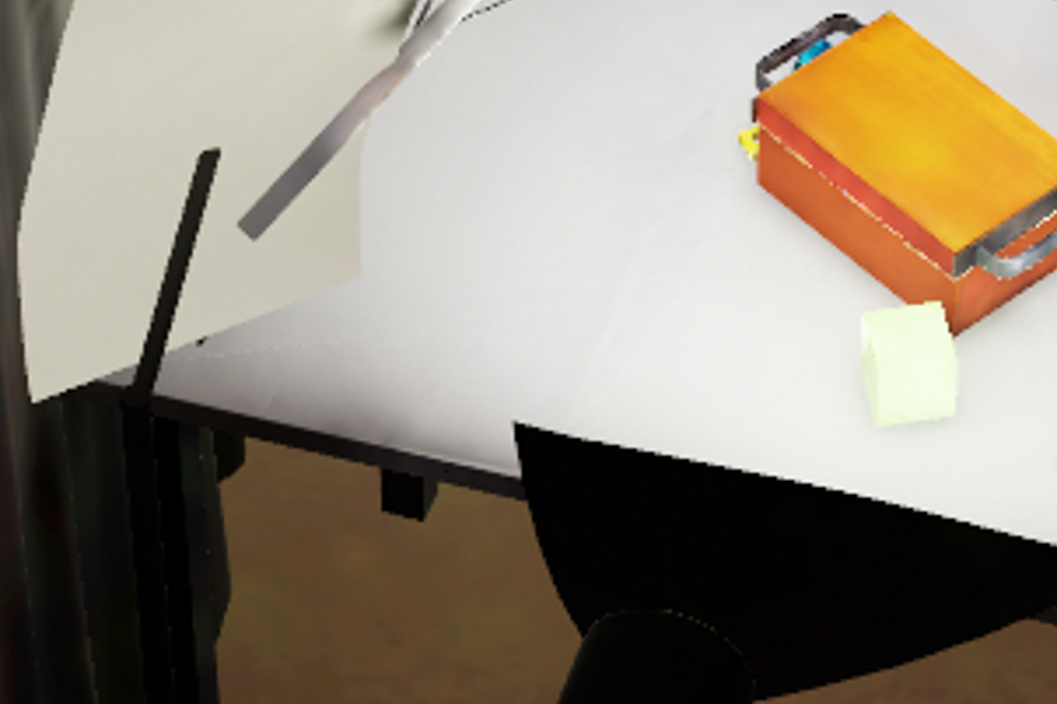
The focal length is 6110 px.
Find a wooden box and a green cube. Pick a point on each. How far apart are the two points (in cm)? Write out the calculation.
Wooden box: pixel (960, 239), depth ≈ 449.9 cm
Green cube: pixel (901, 341), depth ≈ 447.2 cm
Difference across the image ≈ 8.5 cm
Depth difference = 449.9 − 447.2 = 2.7 cm
Total distance = √(difference across the image² + depth difference²) = √(8.5² + 2.7²) = 8.9 cm
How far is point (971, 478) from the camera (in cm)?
446.1
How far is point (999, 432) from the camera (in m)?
4.494
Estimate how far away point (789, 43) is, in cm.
464.8
